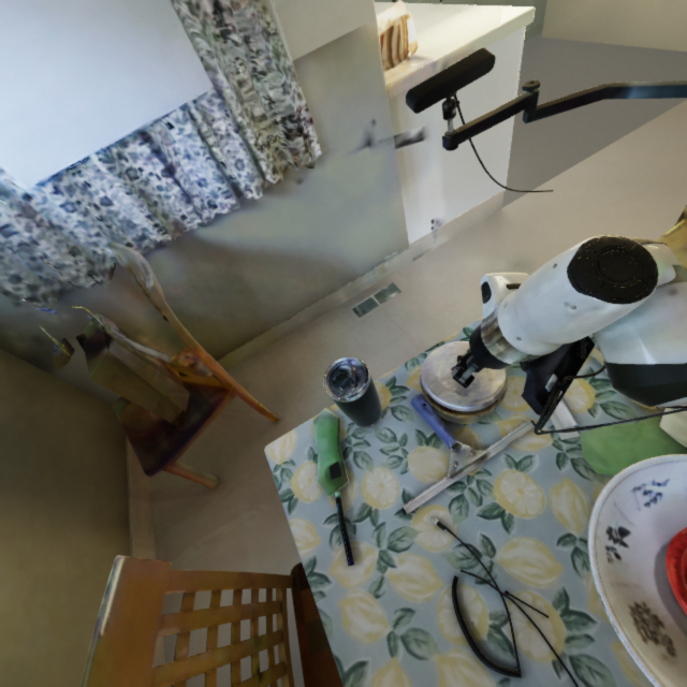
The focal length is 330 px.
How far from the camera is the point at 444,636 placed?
0.503 metres

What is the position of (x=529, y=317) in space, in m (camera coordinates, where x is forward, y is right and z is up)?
(0.355, 0.199, 0.028)

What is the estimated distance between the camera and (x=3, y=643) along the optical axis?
85.0cm

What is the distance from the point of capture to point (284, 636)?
0.755 m

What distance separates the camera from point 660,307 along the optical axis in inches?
12.80

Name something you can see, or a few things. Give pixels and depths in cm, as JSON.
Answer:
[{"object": "black curved strip", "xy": [492, 663], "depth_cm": 46.3}, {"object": "chair", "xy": [134, 645], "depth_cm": 47.3}, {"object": "dark tumbler cup", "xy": [361, 405], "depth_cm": 61.4}]

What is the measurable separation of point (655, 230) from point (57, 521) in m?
2.884

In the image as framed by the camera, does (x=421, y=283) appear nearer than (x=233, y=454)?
No

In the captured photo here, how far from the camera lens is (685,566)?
1.510 feet

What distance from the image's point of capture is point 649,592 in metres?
0.462

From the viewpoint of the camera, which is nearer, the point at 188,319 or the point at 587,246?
the point at 587,246

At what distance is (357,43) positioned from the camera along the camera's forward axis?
46.40 inches

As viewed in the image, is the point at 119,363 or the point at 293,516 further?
the point at 119,363

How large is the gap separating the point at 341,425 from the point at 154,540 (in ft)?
4.297

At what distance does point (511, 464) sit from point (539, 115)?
2.511ft

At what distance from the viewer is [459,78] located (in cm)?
61.1

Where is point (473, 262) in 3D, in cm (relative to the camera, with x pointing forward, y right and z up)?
(189.2, 74.4, 46.2)

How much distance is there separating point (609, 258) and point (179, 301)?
5.179 feet
